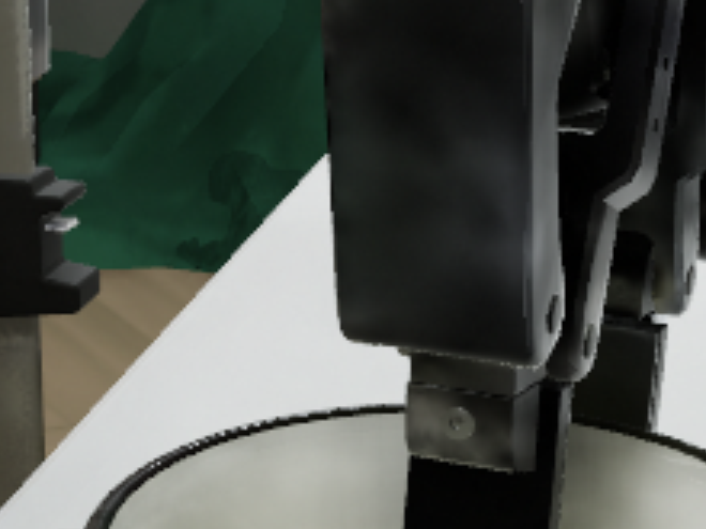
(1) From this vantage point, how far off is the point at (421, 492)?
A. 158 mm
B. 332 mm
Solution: B
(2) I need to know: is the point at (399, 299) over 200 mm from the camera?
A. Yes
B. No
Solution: A
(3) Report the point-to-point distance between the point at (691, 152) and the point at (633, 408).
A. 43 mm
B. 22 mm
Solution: A
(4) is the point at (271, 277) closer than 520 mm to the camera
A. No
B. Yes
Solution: A
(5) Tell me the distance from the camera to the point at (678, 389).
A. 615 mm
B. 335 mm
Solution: A
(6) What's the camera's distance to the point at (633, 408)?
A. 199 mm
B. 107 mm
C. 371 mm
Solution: C
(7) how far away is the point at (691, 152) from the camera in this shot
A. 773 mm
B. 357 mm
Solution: B
